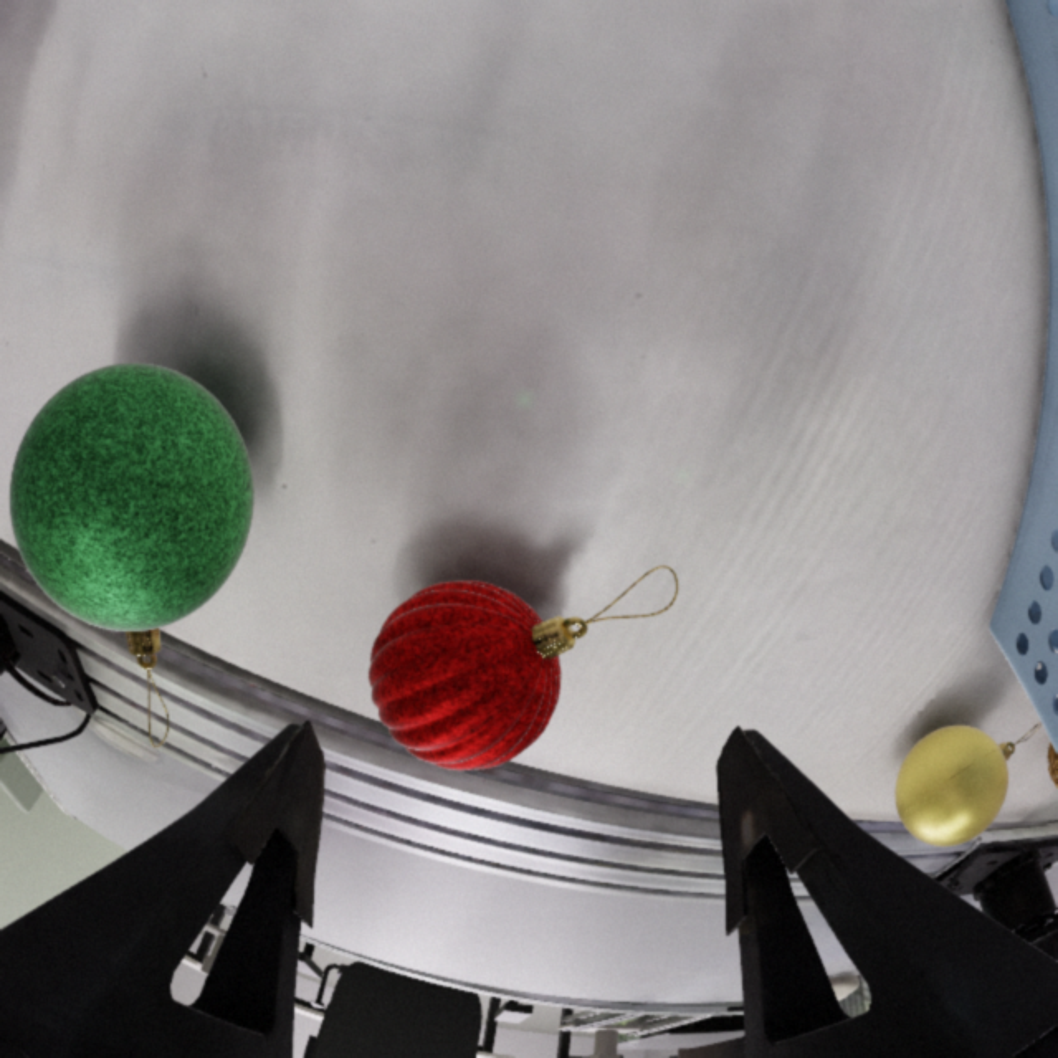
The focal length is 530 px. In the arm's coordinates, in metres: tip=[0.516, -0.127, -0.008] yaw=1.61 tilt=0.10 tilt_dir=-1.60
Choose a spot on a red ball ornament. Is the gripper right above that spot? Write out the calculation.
Red ball ornament: pixel (481, 705)
Where the gripper would land: (553, 546)
Gap right in the picture ≈ -0.014 m
Gap up in the picture ≈ -0.017 m
Picture right, in the arm's axes = (cos(yaw), sin(yaw)) = (cos(1.61), sin(1.61)) = (-0.039, 0.999)
Picture up, in the arm's axes = (-sin(yaw), cos(yaw)) = (-0.999, -0.039)
Move = gap right × picture right + gap up × picture up = -0.014 × (-0.039, 0.999) + (-0.017) × (-0.999, -0.039) = (0.018, -0.013) m
Goal = tip + move = (0.516, -0.127) + (0.018, -0.013) = (0.534, -0.140) m
Distance to move = √(0.018² + (-0.013)²) = 0.022 m
Lined up (within 0.02 m)? 0.022 ≥ 0.02, so no
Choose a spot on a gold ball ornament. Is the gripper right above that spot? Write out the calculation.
Gold ball ornament: pixel (943, 771)
Where the gripper would land: (553, 546)
Gap right in the picture ≈ 0.173 m
Gap up in the picture ≈ -0.079 m
Picture right, in the arm's axes = (cos(yaw), sin(yaw)) = (cos(1.61), sin(1.61)) = (-0.039, 0.999)
Picture up, in the arm's axes = (-sin(yaw), cos(yaw)) = (-0.999, -0.039)
Move = gap right × picture right + gap up × picture up = 0.173 × (-0.039, 0.999) + (-0.079) × (-0.999, -0.039) = (0.072, 0.176) m
Goal = tip + move = (0.516, -0.127) + (0.072, 0.176) = (0.588, 0.049) m
Distance to move = √(0.072² + 0.176²) = 0.190 m
Lined up (within 0.02 m)? 0.190 ≥ 0.02, so no
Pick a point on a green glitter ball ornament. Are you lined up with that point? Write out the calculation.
Green glitter ball ornament: pixel (113, 554)
Where the gripper would land: (553, 546)
Gap right in the picture ≈ -0.098 m
Gap up in the picture ≈ 0.031 m
Picture right, in the arm's axes = (cos(yaw), sin(yaw)) = (cos(1.61), sin(1.61)) = (-0.039, 0.999)
Picture up, in the arm's axes = (-sin(yaw), cos(yaw)) = (-0.999, -0.039)
Move = gap right × picture right + gap up × picture up = -0.098 × (-0.039, 0.999) + 0.031 × (-0.999, -0.039) = (-0.027, -0.099) m
Goal = tip + move = (0.516, -0.127) + (-0.027, -0.099) = (0.489, -0.226) m
Distance to move = √((-0.027)² + (-0.099)²) = 0.103 m
Lined up (within 0.02 m)? 0.103 ≥ 0.02, so no
